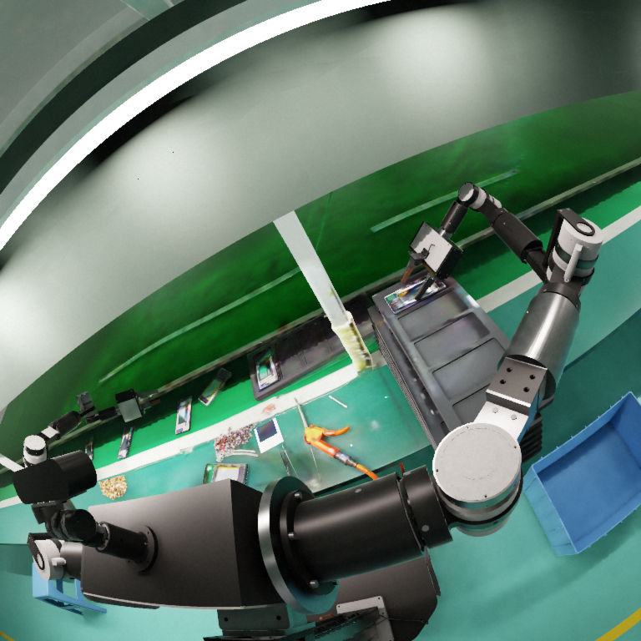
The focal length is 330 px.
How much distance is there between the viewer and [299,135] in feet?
1.536

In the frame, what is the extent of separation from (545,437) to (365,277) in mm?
1135

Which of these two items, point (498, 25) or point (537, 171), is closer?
point (498, 25)

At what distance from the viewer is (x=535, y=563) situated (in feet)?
2.840

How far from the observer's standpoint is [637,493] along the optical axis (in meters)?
0.788

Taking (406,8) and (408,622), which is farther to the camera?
(408,622)

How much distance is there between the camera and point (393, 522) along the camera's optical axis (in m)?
0.300

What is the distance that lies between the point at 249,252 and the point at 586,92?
1.769 meters

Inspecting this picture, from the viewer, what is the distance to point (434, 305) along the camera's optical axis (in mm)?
826

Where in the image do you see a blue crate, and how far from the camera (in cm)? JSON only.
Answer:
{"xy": [563, 498], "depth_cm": 98.1}

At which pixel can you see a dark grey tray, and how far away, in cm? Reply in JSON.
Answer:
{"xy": [326, 346], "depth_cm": 111.8}

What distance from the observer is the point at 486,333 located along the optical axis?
705 mm

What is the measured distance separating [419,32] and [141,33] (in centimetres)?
44.0

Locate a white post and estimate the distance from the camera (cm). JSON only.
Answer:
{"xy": [330, 301], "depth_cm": 80.9}

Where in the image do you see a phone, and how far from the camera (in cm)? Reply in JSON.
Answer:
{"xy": [218, 384], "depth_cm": 123.7}

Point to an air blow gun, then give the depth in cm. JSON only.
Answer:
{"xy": [311, 434], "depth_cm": 88.7}

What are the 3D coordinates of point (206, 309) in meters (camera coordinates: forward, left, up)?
(1.644, 0.600, 0.059)

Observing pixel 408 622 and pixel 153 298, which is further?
pixel 153 298

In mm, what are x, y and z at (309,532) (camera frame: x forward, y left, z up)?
(326, 13, -248)

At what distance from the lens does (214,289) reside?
175.4cm

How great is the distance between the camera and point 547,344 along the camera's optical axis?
0.325 meters

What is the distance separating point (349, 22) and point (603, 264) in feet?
3.576
